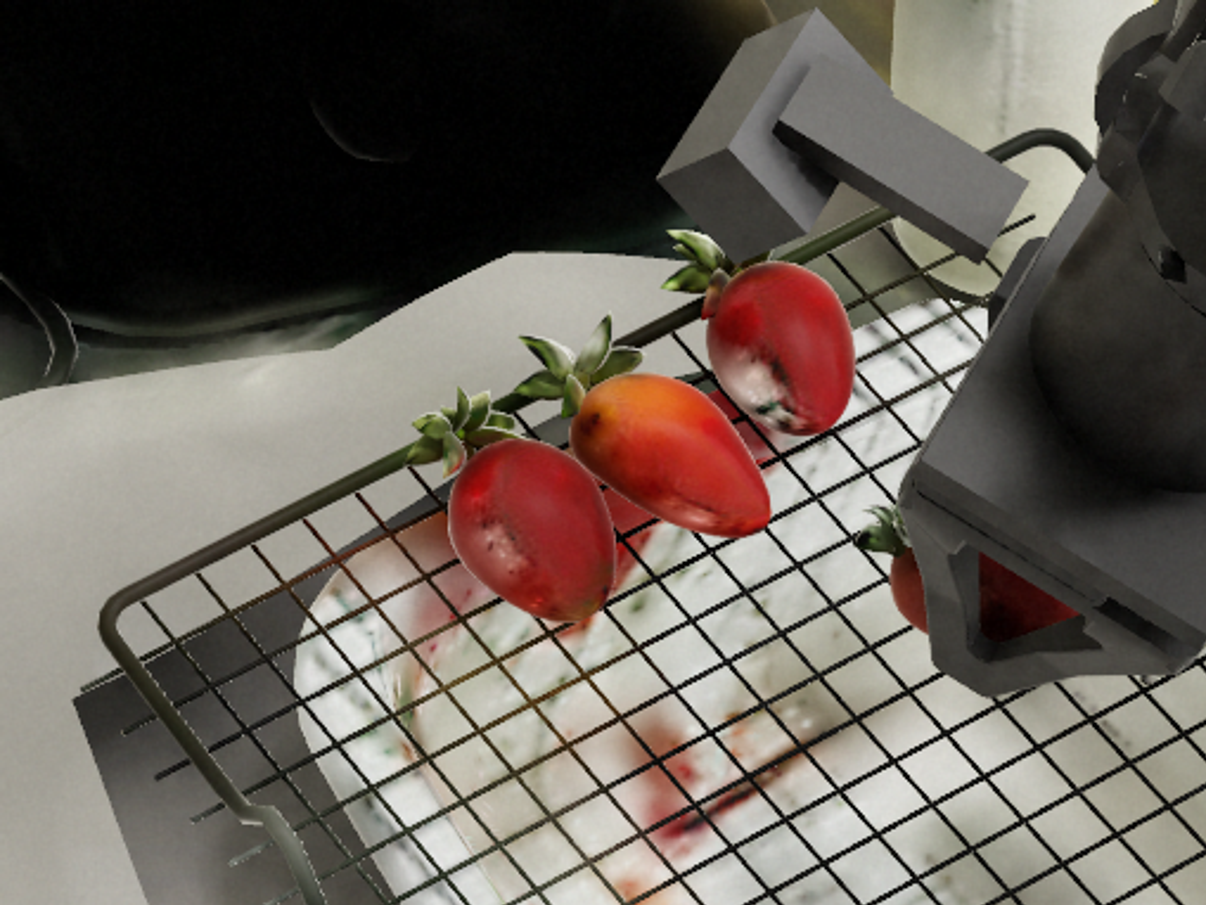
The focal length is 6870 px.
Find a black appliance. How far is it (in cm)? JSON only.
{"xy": [60, 366], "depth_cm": 160.2}
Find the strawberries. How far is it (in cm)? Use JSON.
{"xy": [543, 529], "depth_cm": 145.4}
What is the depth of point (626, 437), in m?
1.473
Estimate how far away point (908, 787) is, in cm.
153.2
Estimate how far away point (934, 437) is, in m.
1.321
